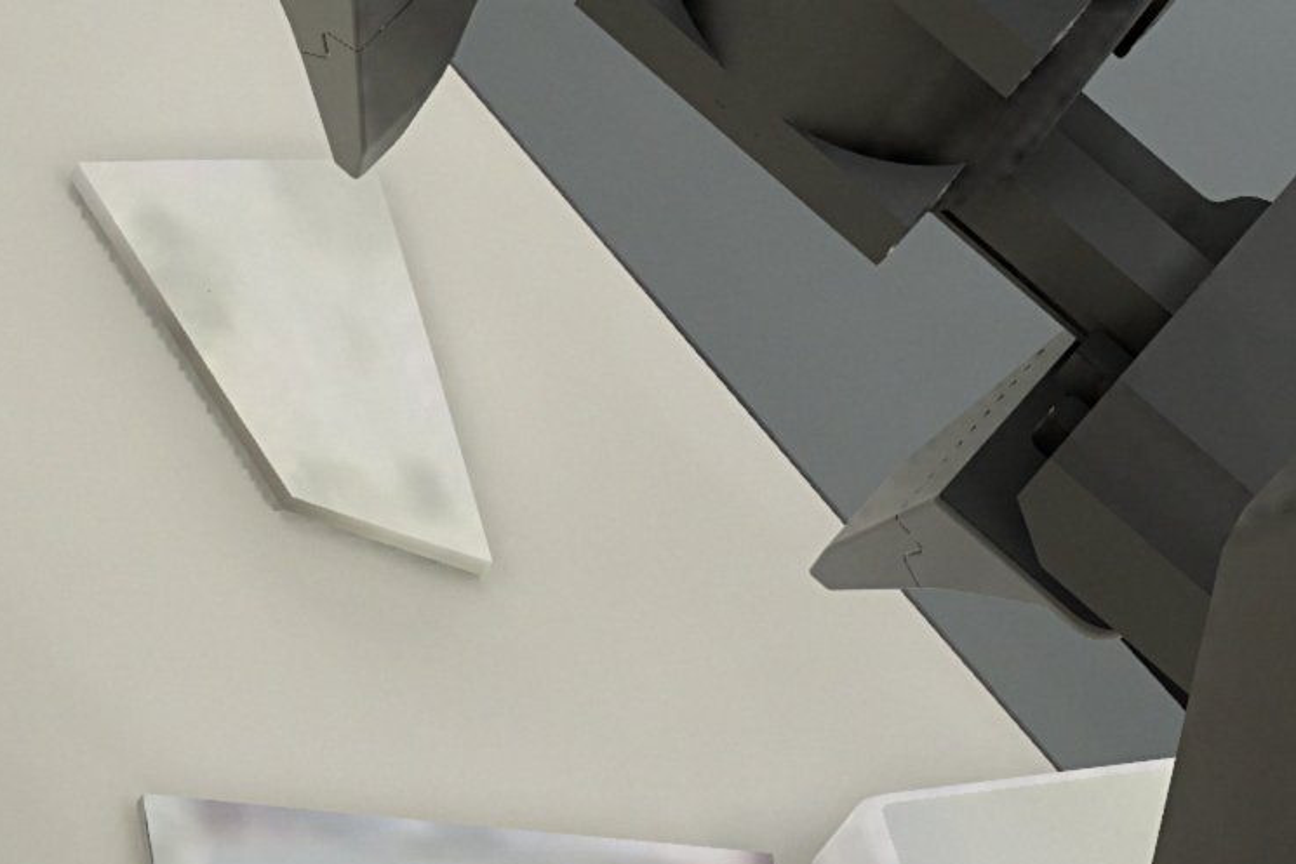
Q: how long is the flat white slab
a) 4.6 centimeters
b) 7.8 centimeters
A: b
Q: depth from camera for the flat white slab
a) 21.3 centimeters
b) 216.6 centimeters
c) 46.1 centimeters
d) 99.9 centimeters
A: d
